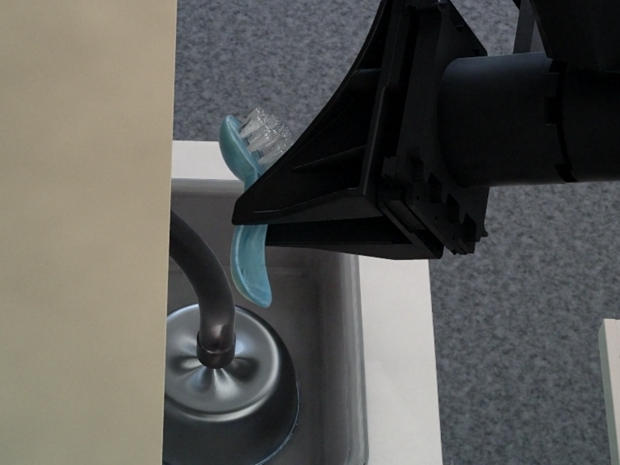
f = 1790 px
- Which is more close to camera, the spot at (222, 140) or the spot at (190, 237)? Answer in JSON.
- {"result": "spot at (222, 140)"}
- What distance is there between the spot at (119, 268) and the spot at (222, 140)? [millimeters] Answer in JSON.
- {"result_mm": 183}
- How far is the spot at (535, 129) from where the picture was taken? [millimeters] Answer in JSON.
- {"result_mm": 739}
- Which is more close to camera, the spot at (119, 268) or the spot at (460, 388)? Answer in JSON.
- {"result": "spot at (119, 268)"}
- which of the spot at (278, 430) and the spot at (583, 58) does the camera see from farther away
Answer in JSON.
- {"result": "spot at (278, 430)"}
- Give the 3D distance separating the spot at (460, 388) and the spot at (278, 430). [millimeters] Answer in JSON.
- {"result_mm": 749}
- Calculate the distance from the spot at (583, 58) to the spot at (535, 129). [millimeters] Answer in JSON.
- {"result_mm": 47}
